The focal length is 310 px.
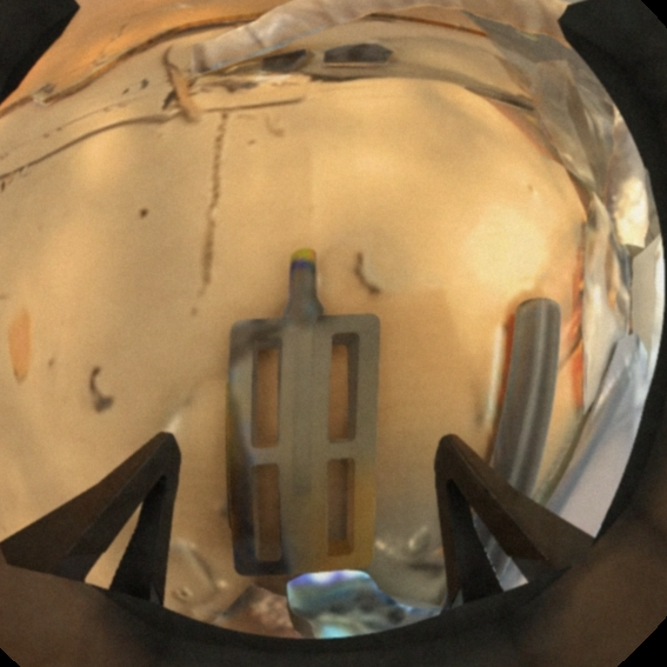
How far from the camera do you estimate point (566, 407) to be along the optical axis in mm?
155

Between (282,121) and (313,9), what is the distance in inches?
3.82

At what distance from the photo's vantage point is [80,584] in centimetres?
0.8

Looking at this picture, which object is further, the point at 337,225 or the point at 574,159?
the point at 574,159

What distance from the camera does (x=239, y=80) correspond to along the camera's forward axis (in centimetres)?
17.8

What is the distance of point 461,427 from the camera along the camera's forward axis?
14.7cm

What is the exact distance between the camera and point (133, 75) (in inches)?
6.88

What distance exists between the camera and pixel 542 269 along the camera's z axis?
171 millimetres

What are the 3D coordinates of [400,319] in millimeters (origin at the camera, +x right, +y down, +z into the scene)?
(33, -7, 154)

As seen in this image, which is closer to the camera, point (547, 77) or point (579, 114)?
point (547, 77)

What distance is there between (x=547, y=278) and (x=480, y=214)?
61mm

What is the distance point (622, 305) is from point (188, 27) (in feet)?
1.601

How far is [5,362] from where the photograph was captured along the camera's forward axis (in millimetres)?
124

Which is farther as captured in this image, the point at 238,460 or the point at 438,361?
the point at 438,361

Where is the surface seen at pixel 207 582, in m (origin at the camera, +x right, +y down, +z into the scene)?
(-0.064, 0.132, 0.119)

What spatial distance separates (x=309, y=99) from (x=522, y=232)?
0.172m

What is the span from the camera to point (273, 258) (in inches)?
6.05
